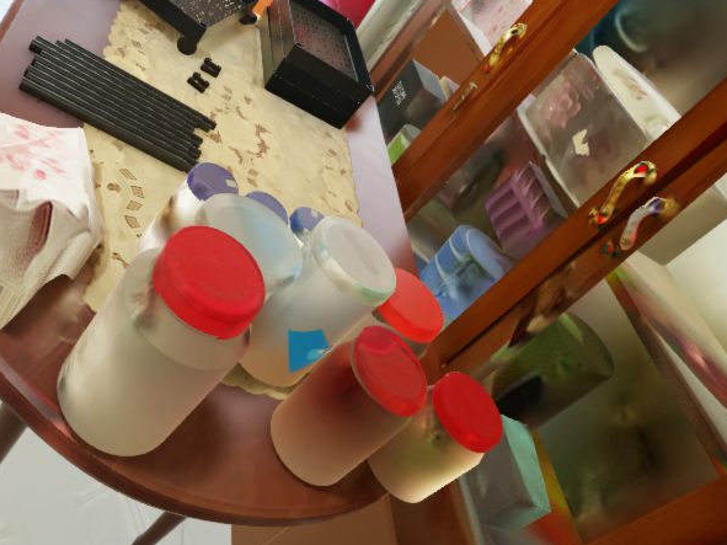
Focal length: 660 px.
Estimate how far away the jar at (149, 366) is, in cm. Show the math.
True size ≈ 11.4 cm
Edge pixels: (93, 317), (195, 406)
Size in the image = sqrt((195 - 93)^2 + (406 - 317)^2) = 135 px
Depth = focal length * true size / size in the image = 660 * 11.4 / 135 = 55.7 cm
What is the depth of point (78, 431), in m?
0.58
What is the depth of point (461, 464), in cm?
72.5
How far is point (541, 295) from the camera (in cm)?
90.5
